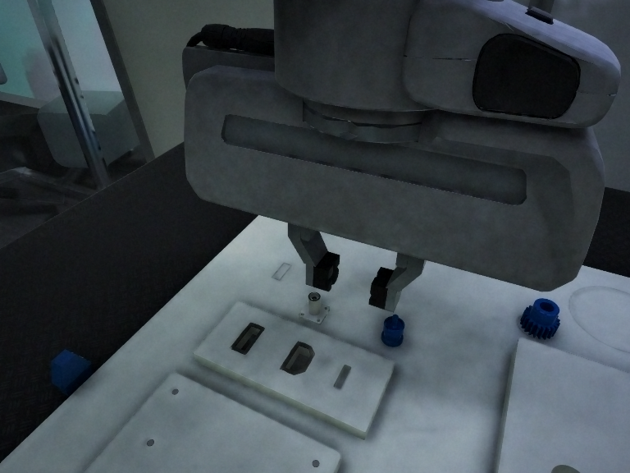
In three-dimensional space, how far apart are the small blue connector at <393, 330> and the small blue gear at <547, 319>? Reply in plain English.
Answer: Around 101 millimeters, point to point.
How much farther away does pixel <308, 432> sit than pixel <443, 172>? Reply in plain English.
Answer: Around 55 millimeters deeper.
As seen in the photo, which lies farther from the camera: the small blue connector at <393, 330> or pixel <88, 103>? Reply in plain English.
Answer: Pixel <88, 103> is deeper.
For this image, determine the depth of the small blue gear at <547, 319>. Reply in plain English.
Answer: Maybe 278 millimeters.
